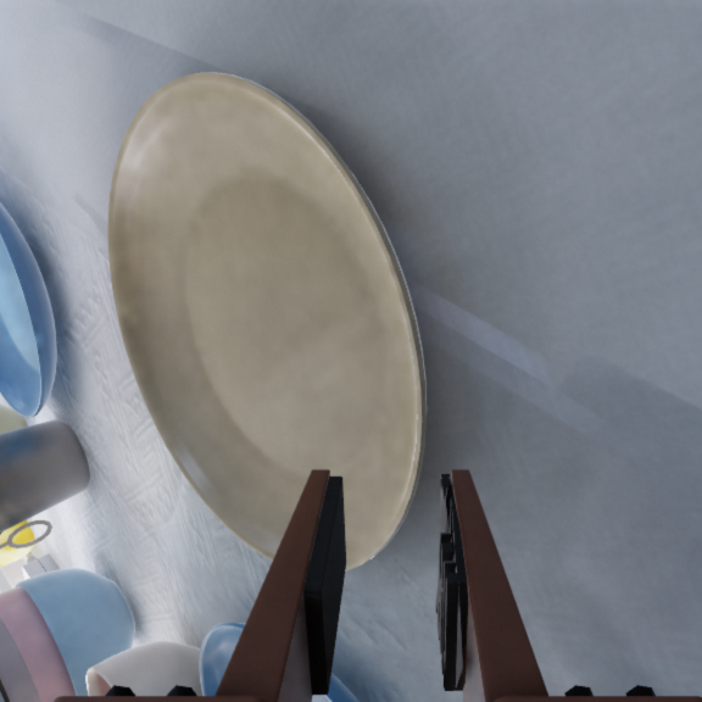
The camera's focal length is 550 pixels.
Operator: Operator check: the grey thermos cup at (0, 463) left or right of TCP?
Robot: Left.
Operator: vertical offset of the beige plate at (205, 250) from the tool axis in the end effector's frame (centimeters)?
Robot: Up: 4.0 centimeters.
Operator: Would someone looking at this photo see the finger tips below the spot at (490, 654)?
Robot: No.
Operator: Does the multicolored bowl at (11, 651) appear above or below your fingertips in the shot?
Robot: Below.
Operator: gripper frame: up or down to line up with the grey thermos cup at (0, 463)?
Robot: Down.
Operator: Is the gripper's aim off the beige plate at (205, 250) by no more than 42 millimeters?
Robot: No.
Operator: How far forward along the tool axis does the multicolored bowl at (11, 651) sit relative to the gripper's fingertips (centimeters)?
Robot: 19.8 centimeters.
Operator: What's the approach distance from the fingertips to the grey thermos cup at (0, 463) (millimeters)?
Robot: 250 millimeters.
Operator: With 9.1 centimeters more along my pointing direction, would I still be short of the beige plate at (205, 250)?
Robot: Yes.
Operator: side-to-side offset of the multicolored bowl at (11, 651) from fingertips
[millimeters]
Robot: Left: 289 millimeters.
